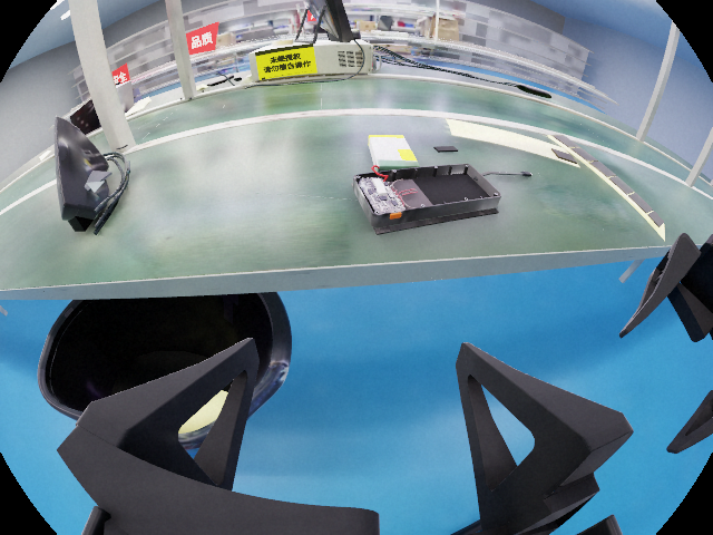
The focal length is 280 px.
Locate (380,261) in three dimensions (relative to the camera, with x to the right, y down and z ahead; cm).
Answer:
(2.2, -0.6, 25.9)

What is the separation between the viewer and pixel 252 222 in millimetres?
294

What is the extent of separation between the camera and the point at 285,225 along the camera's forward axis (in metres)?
0.29

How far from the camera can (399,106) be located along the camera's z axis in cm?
59.2

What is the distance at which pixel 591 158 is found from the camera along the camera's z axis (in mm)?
467

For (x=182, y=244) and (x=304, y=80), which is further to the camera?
(x=304, y=80)

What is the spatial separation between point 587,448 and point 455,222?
0.28 m

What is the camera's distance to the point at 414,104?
61.3 centimetres

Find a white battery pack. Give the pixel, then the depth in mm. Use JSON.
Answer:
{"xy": [400, 155], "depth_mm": 352}

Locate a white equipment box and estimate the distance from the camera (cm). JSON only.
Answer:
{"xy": [277, 67], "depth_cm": 74.6}

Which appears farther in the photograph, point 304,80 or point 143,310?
point 304,80

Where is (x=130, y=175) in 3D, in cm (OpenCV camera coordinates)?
(-44.6, -18.2, 39.7)

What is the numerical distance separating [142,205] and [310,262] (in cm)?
30.7

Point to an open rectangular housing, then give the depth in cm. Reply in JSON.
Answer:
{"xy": [382, 207], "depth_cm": 28.0}

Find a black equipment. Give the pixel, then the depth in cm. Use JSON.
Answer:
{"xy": [78, 158], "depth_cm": 28.6}

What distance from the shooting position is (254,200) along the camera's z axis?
0.32m

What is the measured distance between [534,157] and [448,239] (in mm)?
350

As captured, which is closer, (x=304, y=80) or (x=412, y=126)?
(x=412, y=126)

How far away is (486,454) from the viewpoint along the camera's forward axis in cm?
7.8

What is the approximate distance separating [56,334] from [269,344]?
1.782 ft

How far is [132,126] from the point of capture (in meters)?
0.68

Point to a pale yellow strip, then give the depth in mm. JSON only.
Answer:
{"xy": [641, 206], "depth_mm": 356}

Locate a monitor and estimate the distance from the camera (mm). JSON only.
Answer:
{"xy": [338, 16], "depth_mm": 658}
